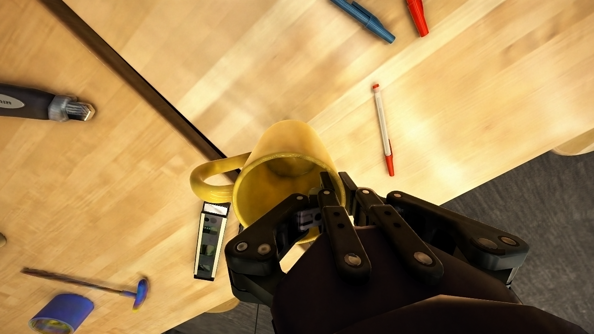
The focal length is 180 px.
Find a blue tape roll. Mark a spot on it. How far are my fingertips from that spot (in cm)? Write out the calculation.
Where the fingertips would meet: at (333, 182), depth ≈ 16.6 cm
Blue tape roll: at (69, 311), depth ≈ 41.4 cm
Ahead = object depth - fingertip depth = 41.4 - 16.6 = 24.8 cm
Right of the fingertips ≈ -55.4 cm
Down from the fingertips ≈ 31.6 cm
Distance = √(ahead² + right² + down²) = √(24.8² + (-55.4)² + 31.6²) = 68.4 cm
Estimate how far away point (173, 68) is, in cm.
23.0
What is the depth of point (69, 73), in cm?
22.9
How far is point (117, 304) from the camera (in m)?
0.462
